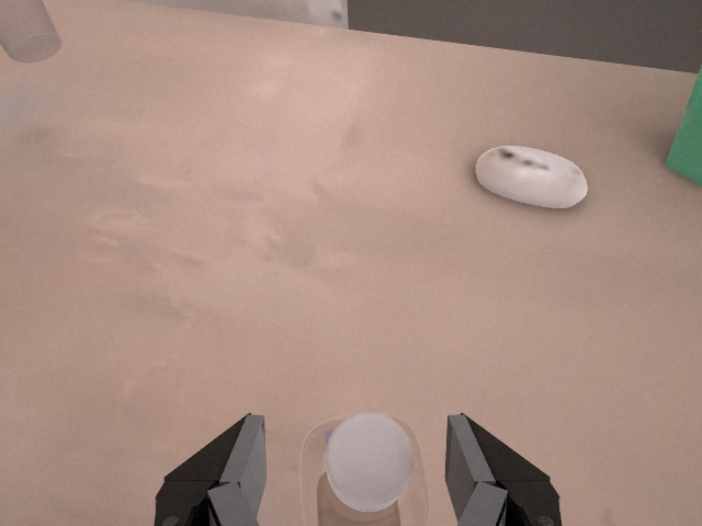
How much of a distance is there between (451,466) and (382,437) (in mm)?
26

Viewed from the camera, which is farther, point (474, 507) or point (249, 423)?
point (249, 423)

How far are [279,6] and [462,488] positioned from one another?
0.90 m

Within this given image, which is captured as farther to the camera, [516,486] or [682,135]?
[682,135]

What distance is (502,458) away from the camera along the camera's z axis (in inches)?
5.57

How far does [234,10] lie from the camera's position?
2.836 feet

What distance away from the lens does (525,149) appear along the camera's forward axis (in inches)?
19.88

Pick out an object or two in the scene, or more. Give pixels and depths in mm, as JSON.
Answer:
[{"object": "white computer mouse", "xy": [505, 180], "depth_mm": 494}]

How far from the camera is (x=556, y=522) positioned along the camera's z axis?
0.12 meters

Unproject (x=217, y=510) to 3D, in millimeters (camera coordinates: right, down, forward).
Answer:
(-35, 65, 120)

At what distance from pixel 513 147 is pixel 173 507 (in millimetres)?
489

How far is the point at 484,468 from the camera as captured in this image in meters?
0.14

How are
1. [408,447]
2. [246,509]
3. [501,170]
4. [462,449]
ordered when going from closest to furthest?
[246,509] → [462,449] → [408,447] → [501,170]

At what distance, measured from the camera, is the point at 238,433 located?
0.508ft

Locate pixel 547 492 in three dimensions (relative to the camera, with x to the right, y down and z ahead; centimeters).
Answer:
(5.5, 6.4, 12.7)

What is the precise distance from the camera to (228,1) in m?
0.85

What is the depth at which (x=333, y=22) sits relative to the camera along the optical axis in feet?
2.69

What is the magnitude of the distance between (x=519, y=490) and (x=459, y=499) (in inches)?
1.10
